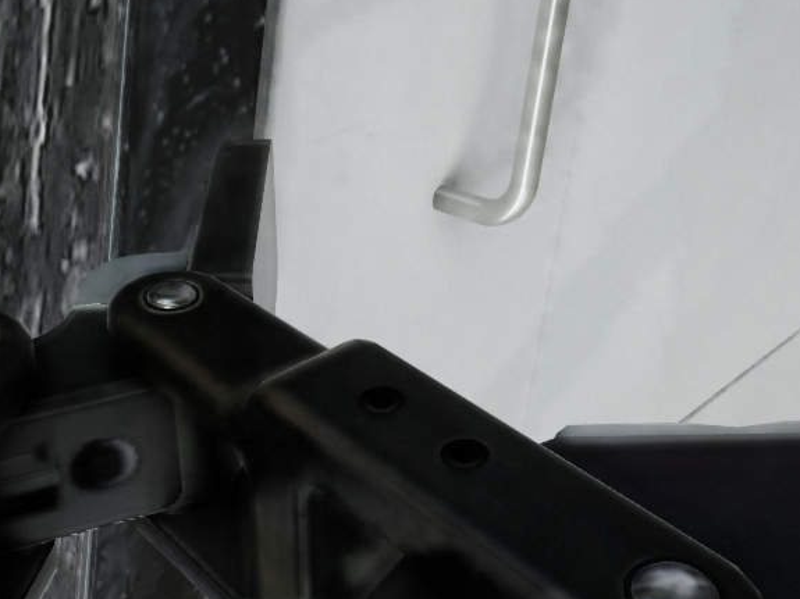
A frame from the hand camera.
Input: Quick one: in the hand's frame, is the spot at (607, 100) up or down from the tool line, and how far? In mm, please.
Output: down 83
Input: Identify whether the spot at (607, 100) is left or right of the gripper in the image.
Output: right
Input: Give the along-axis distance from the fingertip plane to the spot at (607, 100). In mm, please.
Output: 228
